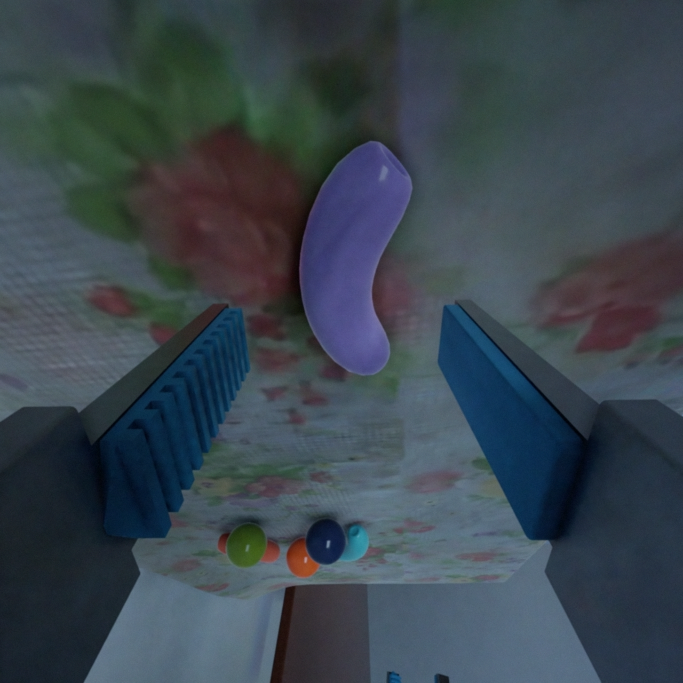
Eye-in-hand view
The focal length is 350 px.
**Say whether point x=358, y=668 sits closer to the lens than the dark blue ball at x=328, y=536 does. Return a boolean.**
false

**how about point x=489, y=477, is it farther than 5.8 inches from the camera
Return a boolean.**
true

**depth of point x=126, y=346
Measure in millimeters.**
129 millimeters

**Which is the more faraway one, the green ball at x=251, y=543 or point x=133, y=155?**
the green ball at x=251, y=543

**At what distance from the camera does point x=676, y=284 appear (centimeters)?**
10.8 centimeters

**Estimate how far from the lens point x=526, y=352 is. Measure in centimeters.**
5.7 centimeters

